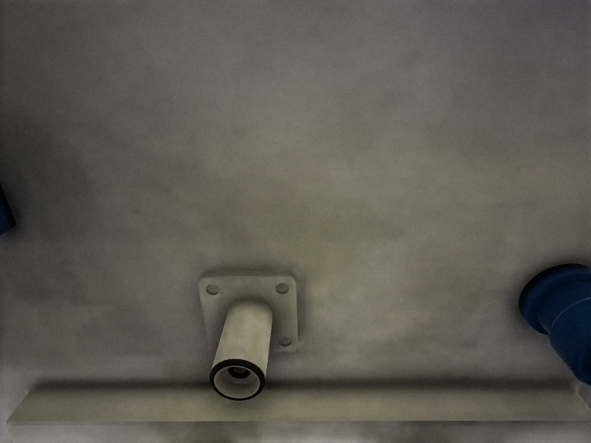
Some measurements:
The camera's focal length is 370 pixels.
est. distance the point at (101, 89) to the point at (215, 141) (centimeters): 1.7
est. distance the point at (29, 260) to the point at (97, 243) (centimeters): 1.4
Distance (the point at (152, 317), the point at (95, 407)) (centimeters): 2.3
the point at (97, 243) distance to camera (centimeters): 6.4
